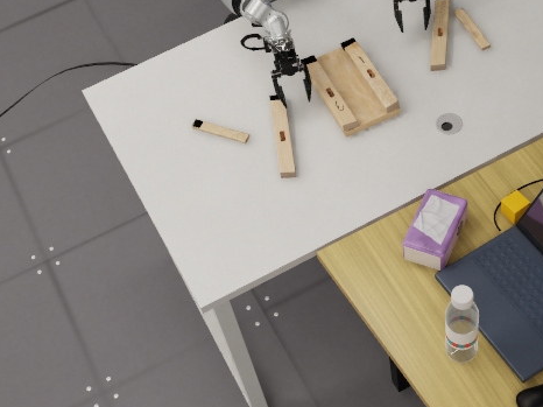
[request] Given point 89,327 and the tissue at 430,224, return the one closer to the camera.
[reply] the tissue at 430,224
[request] 1.7 m: is the long wooden block at 282,133 farther than that from the camera? Answer yes or no.
[reply] yes
[request] Length of the straight line joining the tissue at 430,224 and point 280,271?
[reply] roughly 0.33 m
[request] Quick one: point 478,116 nearer the lens than point 76,366? Answer yes or no.
[reply] yes
[request] Report the point-to-point distance between the long wooden block at 282,133 and point 224,106.
[reply] roughly 0.17 m
[request] Camera-to-point 280,271 range?
[reply] roughly 2.18 m
